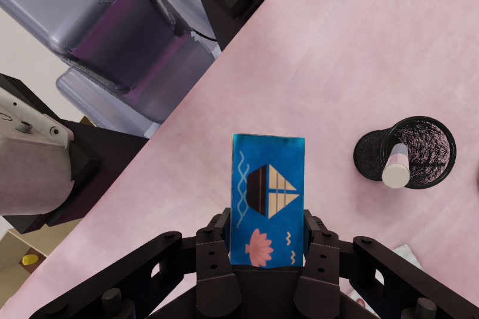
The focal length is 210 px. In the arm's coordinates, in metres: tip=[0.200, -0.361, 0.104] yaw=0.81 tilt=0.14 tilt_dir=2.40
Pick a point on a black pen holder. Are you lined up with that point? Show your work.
Black pen holder: at (376, 145)
Where the gripper would land: (266, 213)
Error right in the picture ≈ 0.148 m
Error up in the picture ≈ 0.072 m
Picture right, in the arm's axes = (cos(yaw), sin(yaw)) = (cos(0.81), sin(0.81)) = (0.689, 0.724)
Picture up, in the arm's axes = (-sin(yaw), cos(yaw)) = (-0.724, 0.689)
Move = error right × picture right + error up × picture up = 0.148 × (0.689, 0.724) + 0.072 × (-0.724, 0.689) = (0.050, 0.157) m
New position = tip + move = (0.200, -0.361) + (0.050, 0.157) = (0.250, -0.204) m
Distance to move = √(0.050² + 0.157²) = 0.165 m
Lined up (within 0.02 m)? 0.165 ≥ 0.02, so no
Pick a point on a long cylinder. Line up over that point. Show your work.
Long cylinder: at (400, 153)
Where the gripper would land: (266, 213)
Error right in the picture ≈ 0.151 m
Error up in the picture ≈ 0.058 m
Picture right, in the arm's axes = (cos(yaw), sin(yaw)) = (cos(0.81), sin(0.81)) = (0.689, 0.724)
Picture up, in the arm's axes = (-sin(yaw), cos(yaw)) = (-0.724, 0.689)
Move = error right × picture right + error up × picture up = 0.151 × (0.689, 0.724) + 0.058 × (-0.724, 0.689) = (0.062, 0.149) m
New position = tip + move = (0.200, -0.361) + (0.062, 0.149) = (0.262, -0.212) m
Distance to move = √(0.062² + 0.149²) = 0.161 m
Lined up to begin with (within 0.02 m)? 0.161 ≥ 0.02, so no
